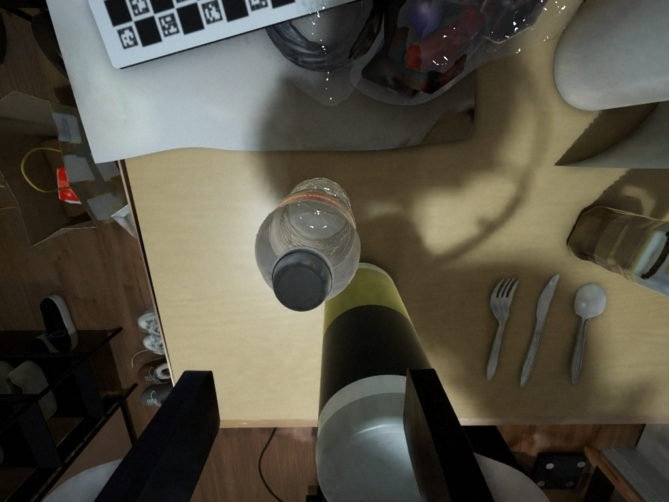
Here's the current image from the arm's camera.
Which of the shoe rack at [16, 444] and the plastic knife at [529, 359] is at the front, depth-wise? the plastic knife
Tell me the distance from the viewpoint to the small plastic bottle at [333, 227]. 16.4 cm
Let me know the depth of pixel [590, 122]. 30.2 cm
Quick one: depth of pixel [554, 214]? 33.1 cm
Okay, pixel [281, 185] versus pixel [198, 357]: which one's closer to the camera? pixel [281, 185]
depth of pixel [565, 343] 38.5 cm
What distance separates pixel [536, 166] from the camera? 31.5 cm
